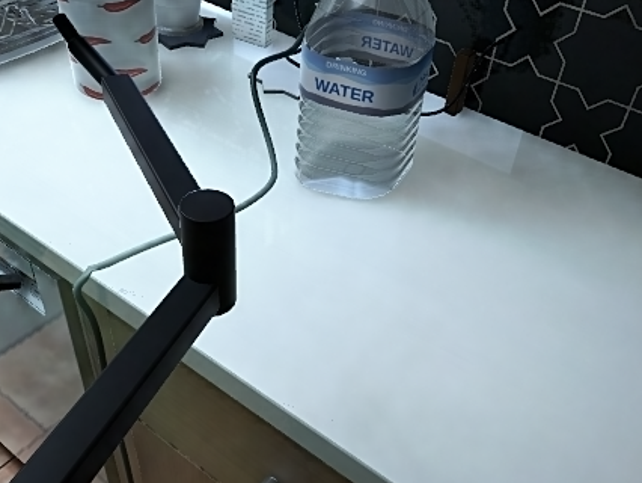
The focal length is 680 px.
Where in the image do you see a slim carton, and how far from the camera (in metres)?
(259, 3), 1.169 metres

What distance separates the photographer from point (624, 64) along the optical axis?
924 millimetres

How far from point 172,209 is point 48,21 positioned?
1037 mm

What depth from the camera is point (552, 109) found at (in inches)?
40.17

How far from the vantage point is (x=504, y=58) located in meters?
1.027

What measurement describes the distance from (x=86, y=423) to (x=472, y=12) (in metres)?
0.919

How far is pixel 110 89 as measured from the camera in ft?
1.384

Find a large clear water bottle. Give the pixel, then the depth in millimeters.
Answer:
(377, 130), 831 millimeters

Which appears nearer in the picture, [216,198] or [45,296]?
[216,198]

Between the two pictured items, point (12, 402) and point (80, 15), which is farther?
point (12, 402)

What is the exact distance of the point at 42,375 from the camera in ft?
3.590

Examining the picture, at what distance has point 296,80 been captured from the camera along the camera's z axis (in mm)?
1120

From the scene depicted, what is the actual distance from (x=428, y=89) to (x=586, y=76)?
264 mm

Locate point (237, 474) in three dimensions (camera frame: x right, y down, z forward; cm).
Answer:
(-10.0, 27.7, 80.8)

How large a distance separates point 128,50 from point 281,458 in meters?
0.628

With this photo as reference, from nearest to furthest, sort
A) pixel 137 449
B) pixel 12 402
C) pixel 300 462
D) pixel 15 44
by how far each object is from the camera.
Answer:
1. pixel 300 462
2. pixel 137 449
3. pixel 15 44
4. pixel 12 402

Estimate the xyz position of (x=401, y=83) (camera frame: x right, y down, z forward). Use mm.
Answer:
(95, -185, 799)

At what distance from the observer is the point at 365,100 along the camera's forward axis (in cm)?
80.3

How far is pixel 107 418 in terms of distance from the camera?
0.879 ft
